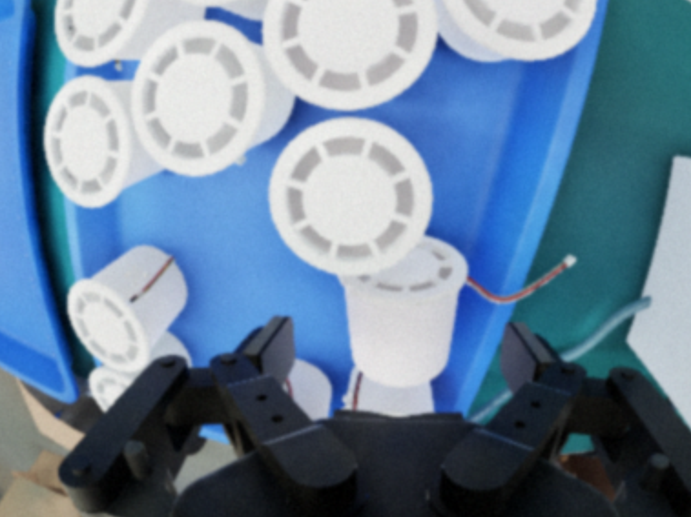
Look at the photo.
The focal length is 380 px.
> From the TCP, which is closer: the surface at (152, 239) or the blue tray seen at (11, 284)?
The surface at (152, 239).
